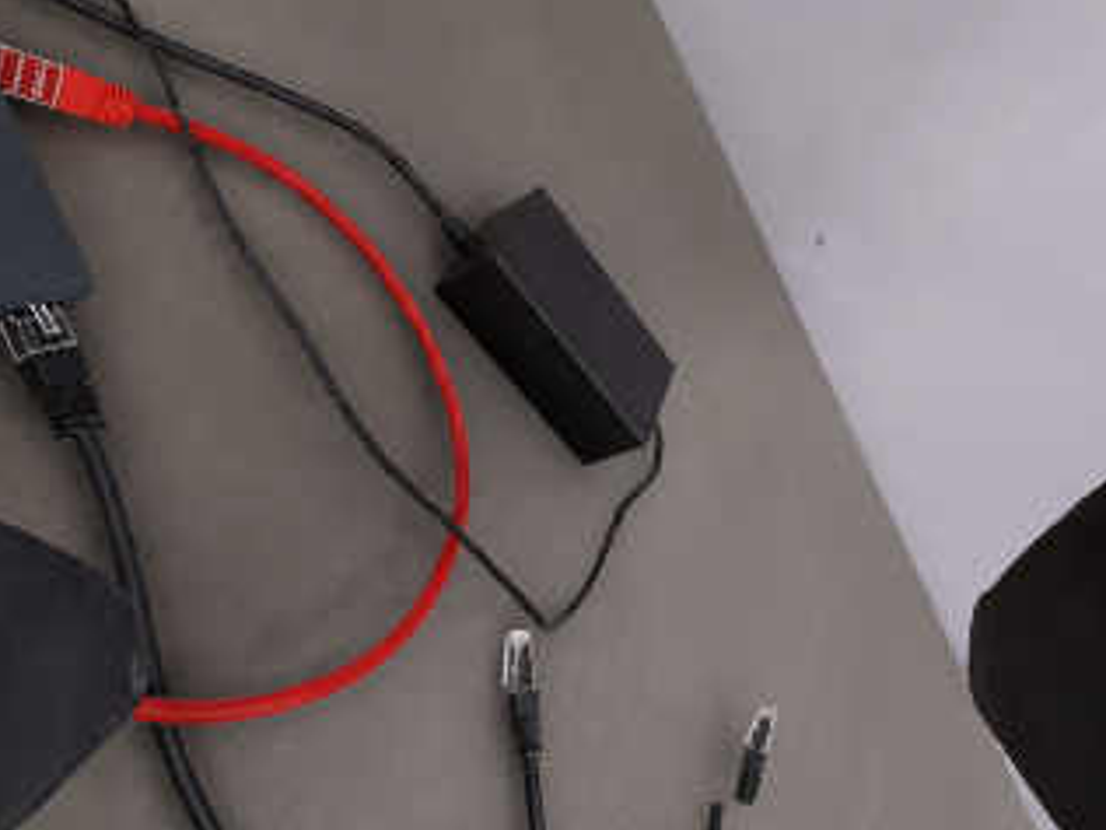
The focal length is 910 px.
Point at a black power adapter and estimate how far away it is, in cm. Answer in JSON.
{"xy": [589, 400], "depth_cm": 38.6}
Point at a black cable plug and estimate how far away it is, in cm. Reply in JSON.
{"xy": [43, 327], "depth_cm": 22.3}
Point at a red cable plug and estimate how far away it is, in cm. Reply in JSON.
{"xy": [64, 89], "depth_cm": 25.5}
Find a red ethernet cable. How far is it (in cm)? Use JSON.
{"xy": [225, 709], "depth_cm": 22.8}
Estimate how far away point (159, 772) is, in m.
0.234
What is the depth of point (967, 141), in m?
0.594
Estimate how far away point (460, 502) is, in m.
0.316
